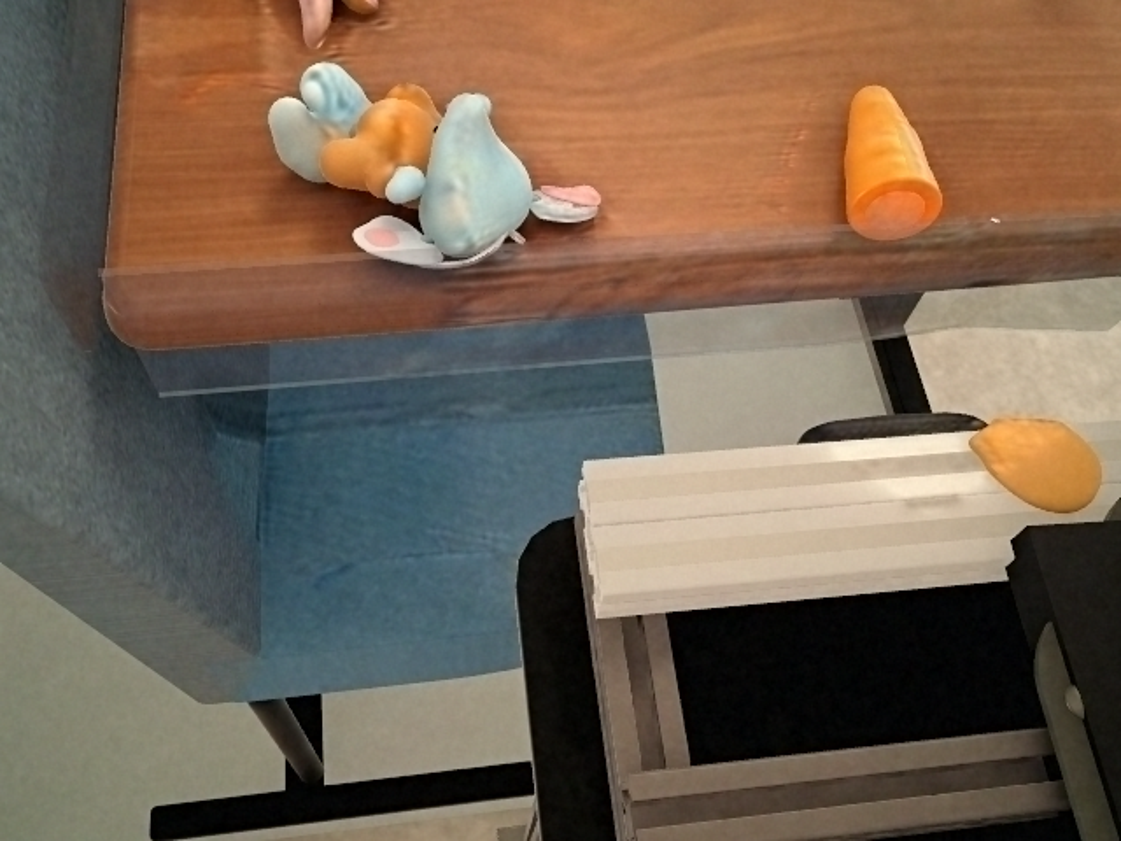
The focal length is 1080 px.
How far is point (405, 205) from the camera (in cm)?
35.7
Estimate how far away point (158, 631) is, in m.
0.42
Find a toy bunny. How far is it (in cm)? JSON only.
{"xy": [312, 25], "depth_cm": 39.4}
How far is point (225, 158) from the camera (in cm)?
37.0
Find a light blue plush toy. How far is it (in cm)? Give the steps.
Pixel: (456, 165)
Endpoints: (273, 141), (597, 209)
Size in the image = sqrt((597 - 273)^2 + (209 - 141)^2) = 331 px
Actual size: about 10.7 cm
Distance from the camera = focal length * actual size / size in the image = 1080 * 10.7 / 331 = 34.9 cm
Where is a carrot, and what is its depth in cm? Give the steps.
Pixel: (871, 172)
Endpoints: (844, 156), (922, 151)
Size in the image = sqrt((922 - 844)^2 + (156 - 151)^2) = 78 px
Actual size: about 2.5 cm
Distance from the camera = focal length * actual size / size in the image = 1080 * 2.5 / 78 = 34.6 cm
